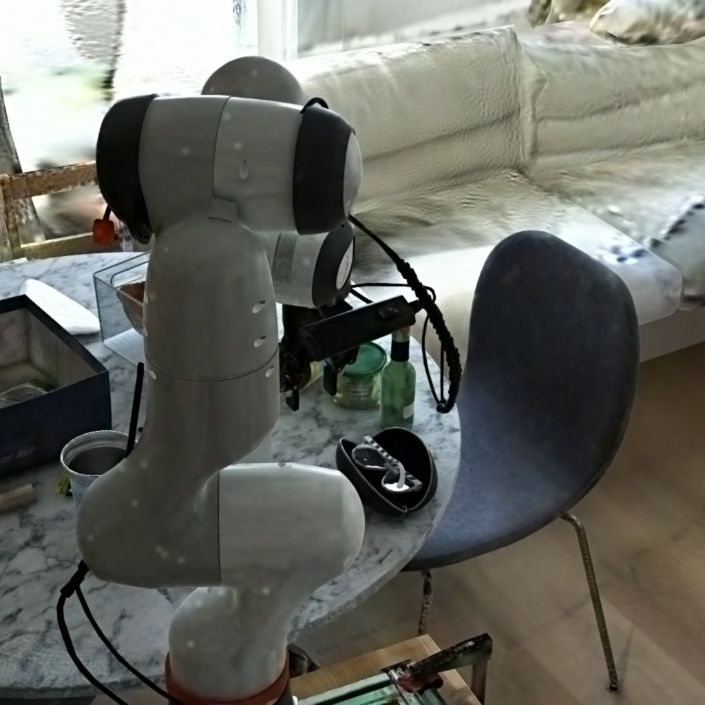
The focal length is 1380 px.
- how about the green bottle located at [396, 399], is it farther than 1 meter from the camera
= Yes
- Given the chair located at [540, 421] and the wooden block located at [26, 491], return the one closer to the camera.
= wooden block
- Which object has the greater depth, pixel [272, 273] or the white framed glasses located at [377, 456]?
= white framed glasses located at [377, 456]
